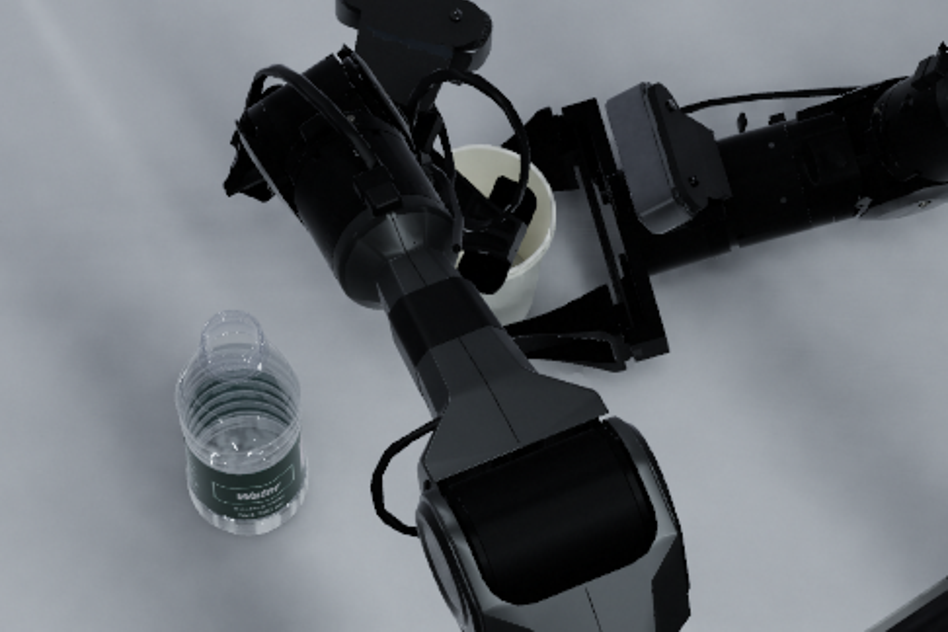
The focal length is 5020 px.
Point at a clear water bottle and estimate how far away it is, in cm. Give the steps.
Location: (244, 455)
Edges: (181, 427), (300, 416)
Apparent span = √((300 − 181)² + (427 − 416)²) = 120 px
True span ≈ 5.8 cm
Depth = focal length × true span ÷ apparent span = 5020 × 5.8 ÷ 120 = 242.6 cm
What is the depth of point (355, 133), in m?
2.174
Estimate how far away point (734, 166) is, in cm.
253.7
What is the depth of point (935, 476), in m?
2.539
